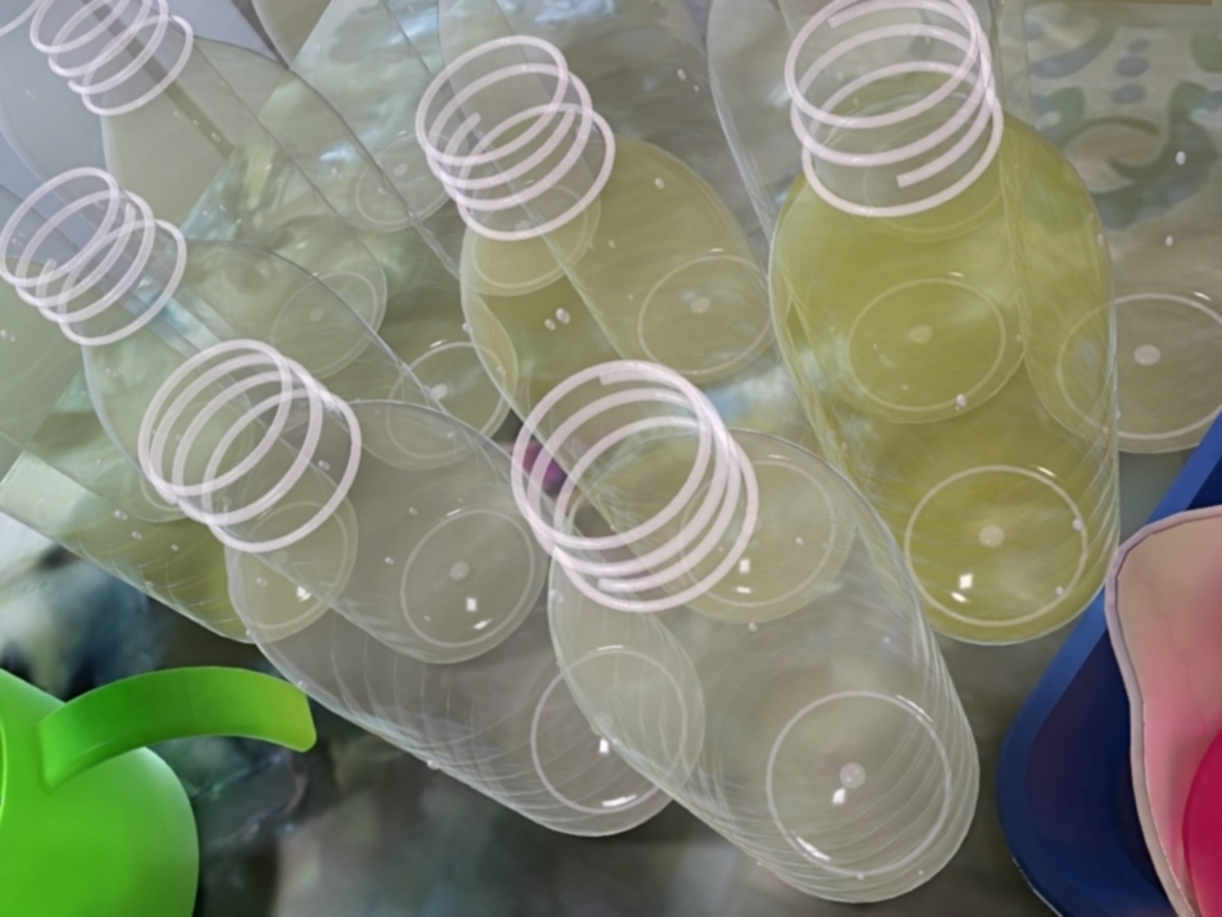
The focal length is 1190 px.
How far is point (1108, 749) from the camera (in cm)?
27.8
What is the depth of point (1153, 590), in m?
0.209
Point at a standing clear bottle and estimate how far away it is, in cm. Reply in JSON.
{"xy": [747, 643], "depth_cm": 17.4}
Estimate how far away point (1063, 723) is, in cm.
26.8
